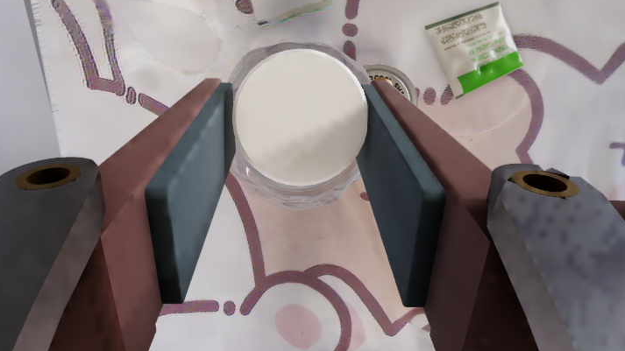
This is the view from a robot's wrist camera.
- how far is the green white sachet located at (482,38) away from the gripper tips
Measure in m.
- 0.334 metres
